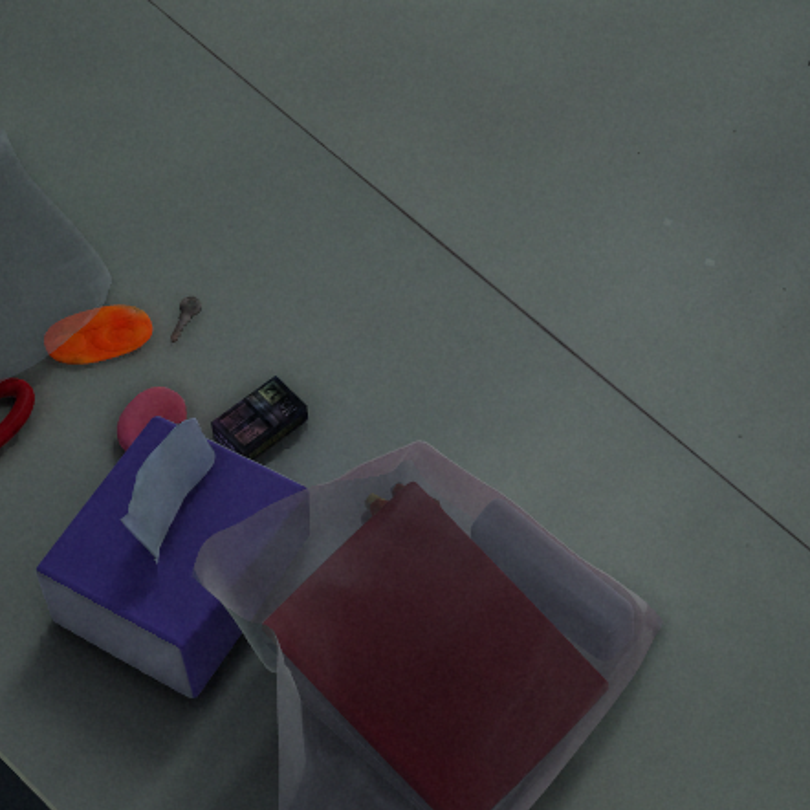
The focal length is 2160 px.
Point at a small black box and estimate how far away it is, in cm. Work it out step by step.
Location: (261, 405)
Edges: (243, 399), (276, 443)
Span in the image = sqrt((276 - 243)^2 + (443 - 399)^2) = 55 px
Actual span ≈ 3.1 cm
Distance = focal length * actual span / span in the image = 2160 * 3.1 / 55 = 121.7 cm
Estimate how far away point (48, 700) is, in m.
1.18
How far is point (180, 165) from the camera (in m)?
1.34
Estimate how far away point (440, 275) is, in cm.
129.6
